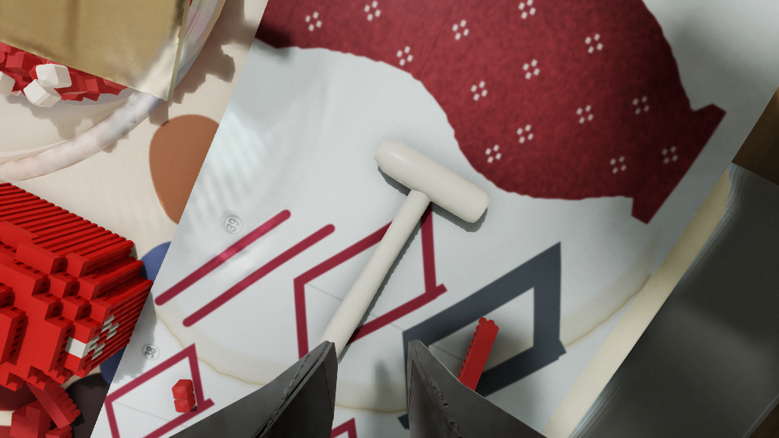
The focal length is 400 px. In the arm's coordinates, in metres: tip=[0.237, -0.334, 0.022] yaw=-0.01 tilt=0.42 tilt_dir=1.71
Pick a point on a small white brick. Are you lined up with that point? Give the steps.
Small white brick: at (58, 73)
Going straight down, the gripper lands at: (386, 262)
Gap right in the image ≈ -0.112 m
Gap up in the image ≈ 0.072 m
Image right, in the arm's axes = (cos(yaw), sin(yaw)) = (cos(-0.01), sin(-0.01)) = (1.000, -0.010)
Image up, in the arm's axes = (-sin(yaw), cos(yaw)) = (0.010, 1.000)
Move = gap right · image right + gap up · image up = -0.112 · (1.000, -0.010) + 0.072 · (0.010, 1.000) = (-0.111, 0.073) m
New position = tip + move = (0.237, -0.334) + (-0.111, 0.073) = (0.126, -0.261) m
Distance to move = √((-0.111)² + 0.073²) = 0.133 m
Lined up (within 0.02 m)? 0.133 ≥ 0.02, so no
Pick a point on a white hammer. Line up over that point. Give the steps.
White hammer: at (437, 184)
Going straight down, the gripper lands at: (386, 262)
Gap right in the image ≈ 0.020 m
Gap up in the image ≈ 0.032 m
Image right, in the arm's axes = (cos(yaw), sin(yaw)) = (cos(-0.01), sin(-0.01)) = (1.000, -0.010)
Image up, in the arm's axes = (-sin(yaw), cos(yaw)) = (0.010, 1.000)
Move = gap right · image right + gap up · image up = 0.020 · (1.000, -0.010) + 0.032 · (0.010, 1.000) = (0.020, 0.032) m
New position = tip + move = (0.237, -0.334) + (0.020, 0.032) = (0.257, -0.302) m
Distance to move = √(0.020² + 0.032²) = 0.038 m
Lined up before the move (within 0.02 m)? 0.038 ≥ 0.02, so no
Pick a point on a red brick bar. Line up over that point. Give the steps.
Red brick bar: at (471, 376)
Going straight down, the gripper lands at: (386, 262)
Gap right in the image ≈ 0.037 m
Gap up in the image ≈ -0.051 m
Image right, in the arm's axes = (cos(yaw), sin(yaw)) = (cos(-0.01), sin(-0.01)) = (1.000, -0.010)
Image up, in the arm's axes = (-sin(yaw), cos(yaw)) = (0.010, 1.000)
Move = gap right · image right + gap up · image up = 0.037 · (1.000, -0.010) + (-0.051) · (0.010, 1.000) = (0.036, -0.051) m
New position = tip + move = (0.237, -0.334) + (0.036, -0.051) = (0.273, -0.385) m
Distance to move = √(0.036² + (-0.051)²) = 0.062 m
Lined up before the move (within 0.02 m)? 0.062 ≥ 0.02, so no
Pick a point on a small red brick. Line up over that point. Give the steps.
Small red brick: at (184, 393)
Going straight down, the gripper lands at: (386, 262)
Gap right in the image ≈ -0.094 m
Gap up in the image ≈ -0.066 m
Image right, in the arm's axes = (cos(yaw), sin(yaw)) = (cos(-0.01), sin(-0.01)) = (1.000, -0.010)
Image up, in the arm's axes = (-sin(yaw), cos(yaw)) = (0.010, 1.000)
Move = gap right · image right + gap up · image up = -0.094 · (1.000, -0.010) + (-0.066) · (0.010, 1.000) = (-0.095, -0.065) m
New position = tip + move = (0.237, -0.334) + (-0.095, -0.065) = (0.142, -0.399) m
Distance to move = √((-0.095)² + (-0.065)²) = 0.115 m
Lined up before the move (within 0.02 m)? 0.115 ≥ 0.02, so no
